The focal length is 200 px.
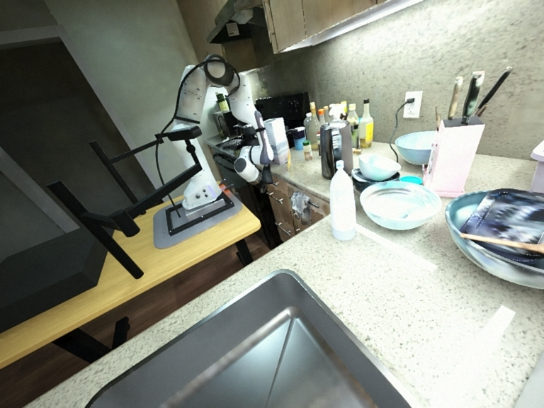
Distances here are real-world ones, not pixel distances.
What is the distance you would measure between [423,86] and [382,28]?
33.2cm

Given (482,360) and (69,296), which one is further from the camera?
(69,296)

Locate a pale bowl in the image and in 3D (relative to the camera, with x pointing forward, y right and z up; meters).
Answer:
(384,165), at (0.777, 0.448, 0.153)

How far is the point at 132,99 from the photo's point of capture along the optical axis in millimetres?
2116

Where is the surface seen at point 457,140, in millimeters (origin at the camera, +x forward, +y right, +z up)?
(569, 538, 184)

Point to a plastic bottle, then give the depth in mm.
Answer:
(343, 231), 582 mm

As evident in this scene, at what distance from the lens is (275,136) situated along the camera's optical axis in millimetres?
1150

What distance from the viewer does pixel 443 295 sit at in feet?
1.370

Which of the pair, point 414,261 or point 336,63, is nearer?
point 414,261

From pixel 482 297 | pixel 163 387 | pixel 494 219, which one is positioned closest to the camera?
pixel 482 297

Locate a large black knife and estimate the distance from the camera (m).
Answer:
(467, 113), 0.535 m

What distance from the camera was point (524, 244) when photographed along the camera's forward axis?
0.362 metres

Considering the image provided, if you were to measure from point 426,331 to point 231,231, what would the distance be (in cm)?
71.4

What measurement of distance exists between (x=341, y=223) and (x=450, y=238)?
28.7cm

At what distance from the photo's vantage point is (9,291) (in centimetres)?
73.1

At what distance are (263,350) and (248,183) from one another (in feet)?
3.372

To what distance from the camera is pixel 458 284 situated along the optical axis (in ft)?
1.408

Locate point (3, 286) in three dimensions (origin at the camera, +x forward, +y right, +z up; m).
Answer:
(0.766, -1.049, -0.323)

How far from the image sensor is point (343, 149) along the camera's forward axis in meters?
0.844

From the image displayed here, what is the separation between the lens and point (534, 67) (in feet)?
2.044
